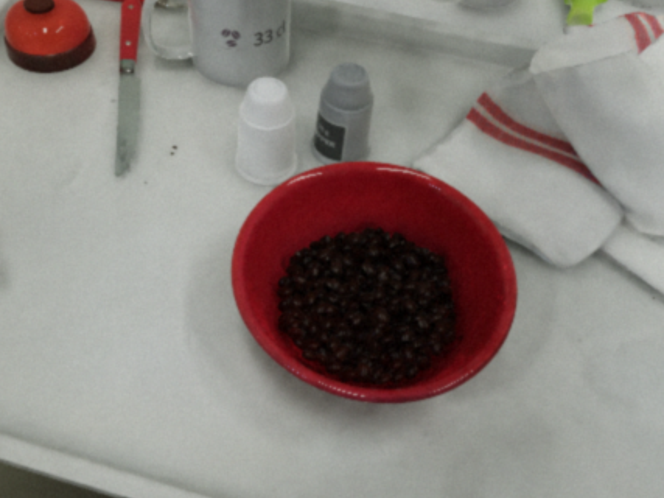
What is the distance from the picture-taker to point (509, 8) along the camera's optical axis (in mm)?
665

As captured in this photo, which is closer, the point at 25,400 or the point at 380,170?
the point at 25,400

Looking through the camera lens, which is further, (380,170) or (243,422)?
(380,170)

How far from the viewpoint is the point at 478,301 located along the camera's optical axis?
0.41 metres

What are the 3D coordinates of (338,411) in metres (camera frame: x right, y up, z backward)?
(0.004, -0.092, -0.394)

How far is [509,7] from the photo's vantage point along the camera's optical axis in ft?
2.19

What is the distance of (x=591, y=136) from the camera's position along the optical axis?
46.6 centimetres

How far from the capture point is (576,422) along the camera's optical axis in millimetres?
404

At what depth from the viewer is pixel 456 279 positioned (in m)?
0.44

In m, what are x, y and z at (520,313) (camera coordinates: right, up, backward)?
(0.121, -0.041, -0.445)

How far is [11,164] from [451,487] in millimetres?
364

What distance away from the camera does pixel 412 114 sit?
1.808 ft

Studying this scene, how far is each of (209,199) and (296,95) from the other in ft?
0.43

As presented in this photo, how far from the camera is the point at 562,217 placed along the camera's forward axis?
0.47 meters

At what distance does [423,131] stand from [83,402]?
0.32 meters

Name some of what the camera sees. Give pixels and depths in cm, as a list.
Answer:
- white salt shaker (258, 136): 45.6 cm
- white towel (599, 148): 46.8 cm
- red handled knife (132, 108): 52.0 cm
- red bowl (457, 237): 43.2 cm

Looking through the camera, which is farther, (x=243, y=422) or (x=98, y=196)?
(x=98, y=196)

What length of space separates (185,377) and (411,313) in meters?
0.14
